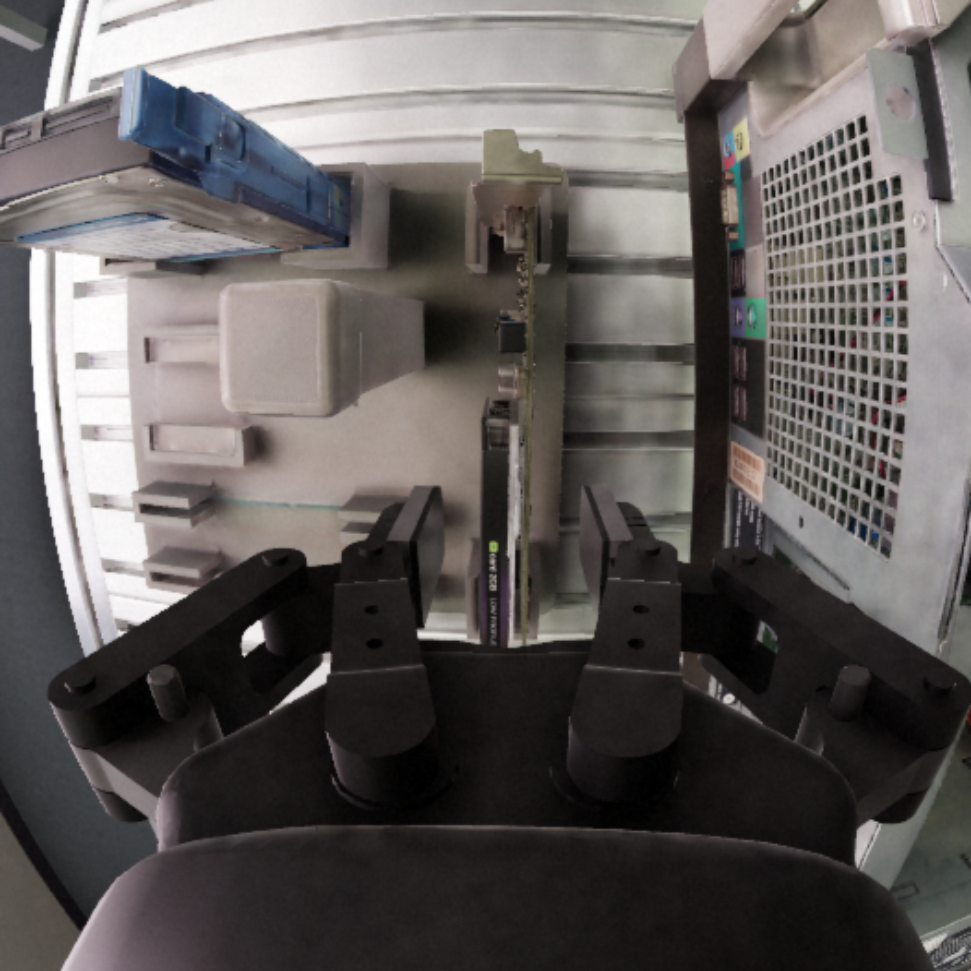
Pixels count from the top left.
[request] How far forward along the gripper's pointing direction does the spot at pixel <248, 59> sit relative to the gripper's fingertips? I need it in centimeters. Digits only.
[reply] 13.4
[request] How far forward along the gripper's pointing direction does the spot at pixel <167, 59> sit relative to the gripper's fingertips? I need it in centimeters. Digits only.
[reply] 13.9
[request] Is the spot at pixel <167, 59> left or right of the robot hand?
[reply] left
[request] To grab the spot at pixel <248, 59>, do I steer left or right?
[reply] left
